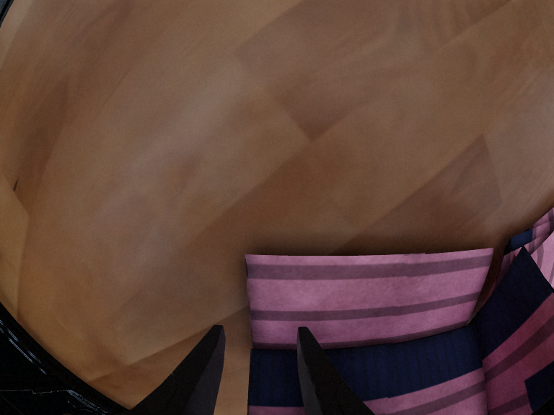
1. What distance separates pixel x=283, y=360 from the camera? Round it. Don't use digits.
eleven centimetres
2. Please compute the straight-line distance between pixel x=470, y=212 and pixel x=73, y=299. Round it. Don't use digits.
twenty-six centimetres
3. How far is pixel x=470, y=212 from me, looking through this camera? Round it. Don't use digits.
nine centimetres
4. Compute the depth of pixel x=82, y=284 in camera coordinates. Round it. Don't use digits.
twelve centimetres
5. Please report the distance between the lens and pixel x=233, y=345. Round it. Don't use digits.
thirteen centimetres
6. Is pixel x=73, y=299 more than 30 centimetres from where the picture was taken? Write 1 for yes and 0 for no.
0
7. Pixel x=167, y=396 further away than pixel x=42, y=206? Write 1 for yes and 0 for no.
0
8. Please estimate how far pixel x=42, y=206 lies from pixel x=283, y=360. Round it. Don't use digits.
sixteen centimetres
